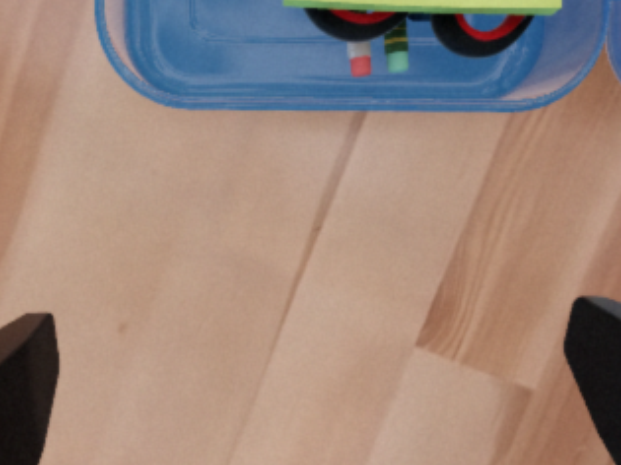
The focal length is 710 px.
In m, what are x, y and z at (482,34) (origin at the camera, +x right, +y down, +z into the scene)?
(0.048, -0.057, 0.212)

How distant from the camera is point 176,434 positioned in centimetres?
23.5

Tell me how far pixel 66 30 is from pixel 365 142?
103 millimetres

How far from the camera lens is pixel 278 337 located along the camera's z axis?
237 mm

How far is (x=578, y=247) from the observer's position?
24.7cm

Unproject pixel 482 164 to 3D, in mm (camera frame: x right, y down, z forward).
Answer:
(54, -22, 240)

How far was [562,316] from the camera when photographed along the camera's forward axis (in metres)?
0.248

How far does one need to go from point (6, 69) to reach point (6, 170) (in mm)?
32

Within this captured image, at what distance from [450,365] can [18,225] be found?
0.151 metres

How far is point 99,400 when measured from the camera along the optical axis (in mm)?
231

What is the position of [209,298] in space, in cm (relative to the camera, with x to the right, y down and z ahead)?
(-3.4, 2.2, 23.3)

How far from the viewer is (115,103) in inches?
8.80

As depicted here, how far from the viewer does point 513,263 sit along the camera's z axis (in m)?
0.245

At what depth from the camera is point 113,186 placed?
0.226 m

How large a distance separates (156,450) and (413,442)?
0.087 metres

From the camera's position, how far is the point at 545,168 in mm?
243
